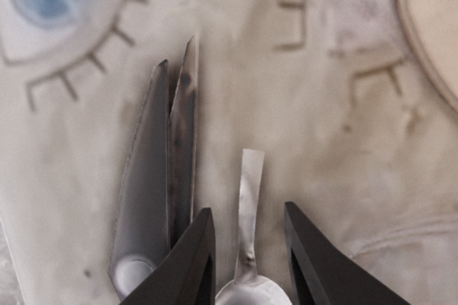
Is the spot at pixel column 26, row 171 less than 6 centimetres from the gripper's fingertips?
Nope
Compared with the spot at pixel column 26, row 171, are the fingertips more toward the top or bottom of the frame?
The fingertips are nearer the bottom of the frame than the spot at pixel column 26, row 171.
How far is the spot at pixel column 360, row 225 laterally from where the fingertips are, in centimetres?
Should be 4.3 centimetres right.
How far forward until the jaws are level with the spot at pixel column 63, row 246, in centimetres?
Roughly 0.6 centimetres ahead of the tips.
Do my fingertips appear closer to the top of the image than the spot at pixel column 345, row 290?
Yep.
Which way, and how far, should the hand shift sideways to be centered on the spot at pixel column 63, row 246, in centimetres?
Just about 7.1 centimetres left.
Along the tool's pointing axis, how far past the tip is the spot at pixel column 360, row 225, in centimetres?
It's 0.6 centimetres.
